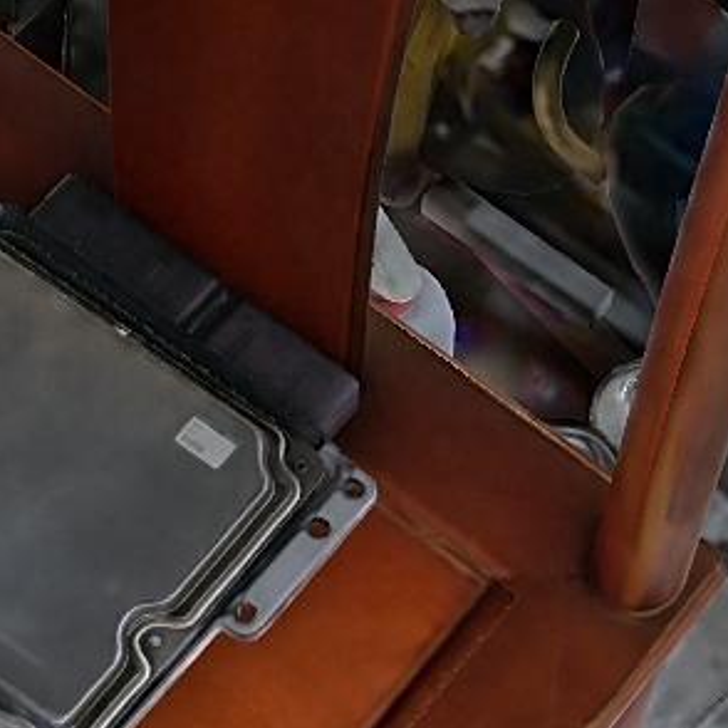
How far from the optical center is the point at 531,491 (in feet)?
3.337

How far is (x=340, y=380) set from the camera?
1009 mm

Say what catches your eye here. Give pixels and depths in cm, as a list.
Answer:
- silver metal enclosure housing (253, 585): 97.0 cm

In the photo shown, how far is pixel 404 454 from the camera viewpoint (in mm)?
1023

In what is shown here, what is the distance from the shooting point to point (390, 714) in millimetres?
982

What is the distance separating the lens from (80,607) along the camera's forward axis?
0.959 m

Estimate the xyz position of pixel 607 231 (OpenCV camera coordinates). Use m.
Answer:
(0.128, -0.070, 1.486)

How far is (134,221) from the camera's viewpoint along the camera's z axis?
1037 mm

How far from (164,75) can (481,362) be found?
581 millimetres

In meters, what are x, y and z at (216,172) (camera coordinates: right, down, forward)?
(-0.051, -0.066, 0.980)

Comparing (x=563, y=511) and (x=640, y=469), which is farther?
(x=563, y=511)

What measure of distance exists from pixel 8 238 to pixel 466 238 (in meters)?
0.481

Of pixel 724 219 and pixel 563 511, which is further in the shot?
pixel 563 511

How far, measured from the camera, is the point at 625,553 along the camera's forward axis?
3.149ft

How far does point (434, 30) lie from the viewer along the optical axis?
1471 mm

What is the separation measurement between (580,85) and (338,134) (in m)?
0.580

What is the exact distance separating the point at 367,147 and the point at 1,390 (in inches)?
6.93
